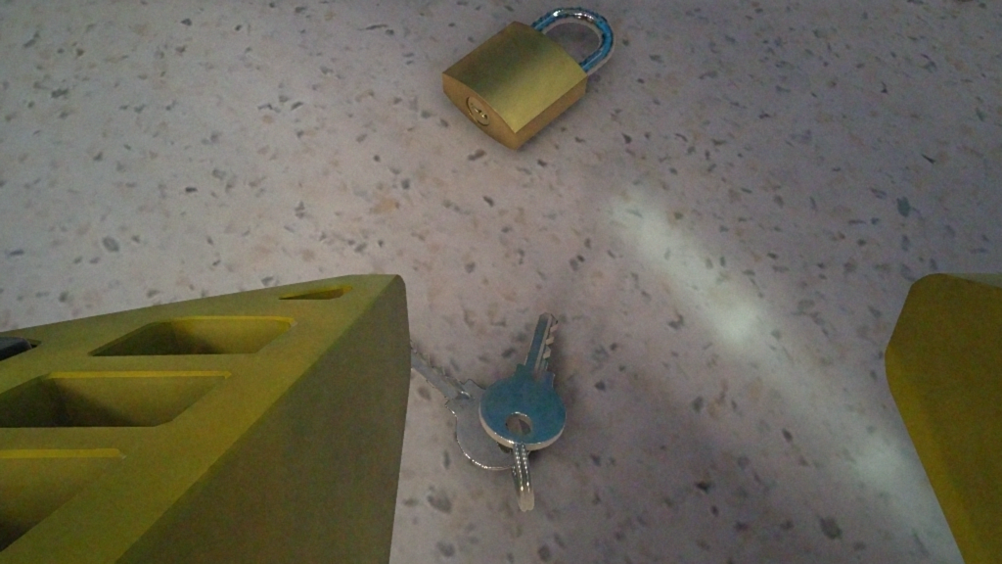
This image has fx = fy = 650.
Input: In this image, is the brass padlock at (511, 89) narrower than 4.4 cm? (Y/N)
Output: Y
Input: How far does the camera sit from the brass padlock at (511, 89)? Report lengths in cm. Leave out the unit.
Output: 14.6
